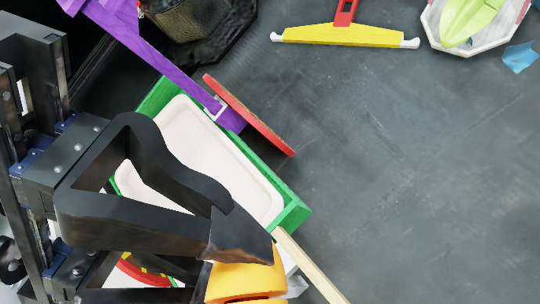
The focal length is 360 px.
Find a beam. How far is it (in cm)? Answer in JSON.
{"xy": [323, 32], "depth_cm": 46.4}
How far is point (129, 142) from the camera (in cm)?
14.6
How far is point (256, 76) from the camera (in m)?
0.509
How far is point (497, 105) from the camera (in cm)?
37.4
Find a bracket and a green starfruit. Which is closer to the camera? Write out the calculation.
Bracket: at (114, 16), depth ≈ 25.5 cm
Green starfruit: at (458, 29), depth ≈ 36.5 cm
Depths: 25.5 < 36.5
Answer: bracket
